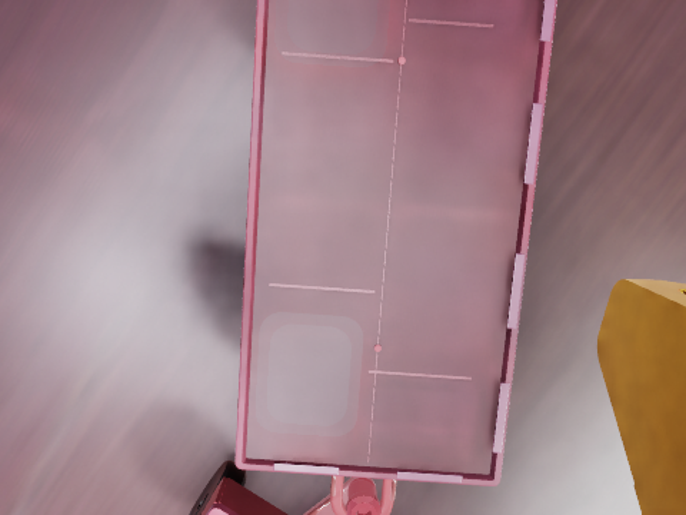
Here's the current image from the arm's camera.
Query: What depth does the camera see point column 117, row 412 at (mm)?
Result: 201 millimeters.
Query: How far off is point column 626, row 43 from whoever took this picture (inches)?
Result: 7.3 inches.
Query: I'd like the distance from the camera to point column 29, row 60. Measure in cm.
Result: 18.4 centimeters.
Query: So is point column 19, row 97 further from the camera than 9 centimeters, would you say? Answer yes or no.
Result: Yes.
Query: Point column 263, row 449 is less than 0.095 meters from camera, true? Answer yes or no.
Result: No.
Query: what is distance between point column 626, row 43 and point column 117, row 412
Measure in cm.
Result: 21.1 centimeters.
